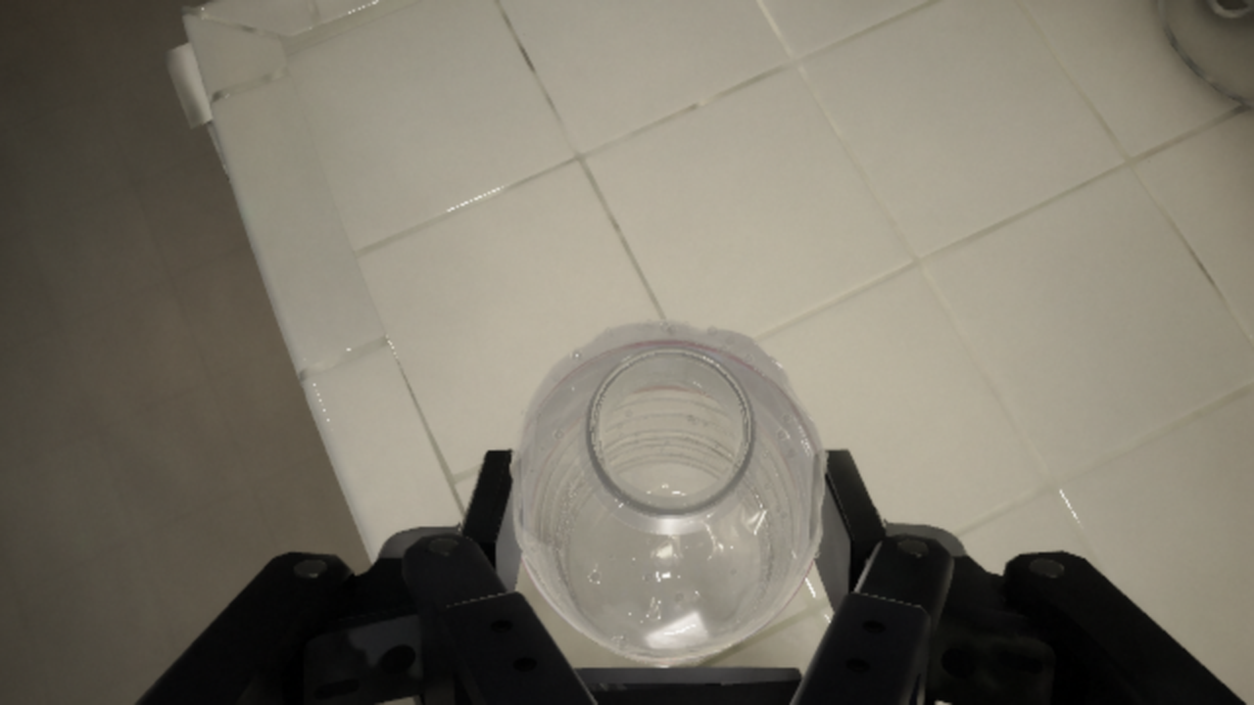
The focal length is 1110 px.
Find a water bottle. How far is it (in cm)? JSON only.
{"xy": [716, 455], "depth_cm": 32.3}
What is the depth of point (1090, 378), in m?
0.47
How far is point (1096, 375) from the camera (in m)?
0.47
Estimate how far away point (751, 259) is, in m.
0.49
